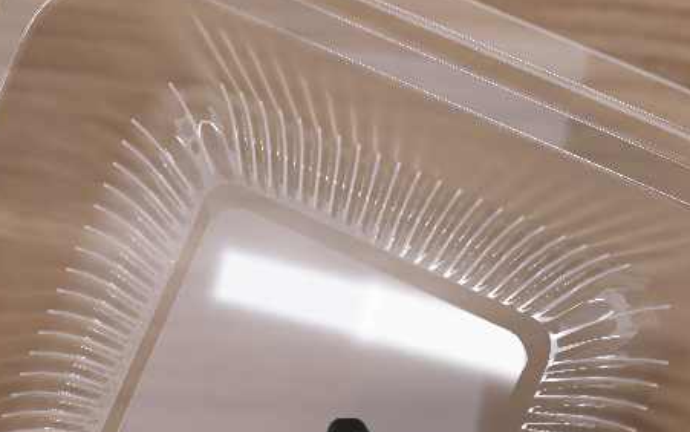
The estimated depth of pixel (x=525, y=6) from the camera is 126 mm.
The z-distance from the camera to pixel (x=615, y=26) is 126 mm.
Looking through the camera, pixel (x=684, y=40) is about 126 mm away.
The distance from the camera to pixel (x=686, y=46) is 126 mm.
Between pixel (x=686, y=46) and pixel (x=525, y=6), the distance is 28 mm.
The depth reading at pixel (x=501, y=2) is 126 mm.
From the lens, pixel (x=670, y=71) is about 126 mm away.
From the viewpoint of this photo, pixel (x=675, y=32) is 126 mm away.
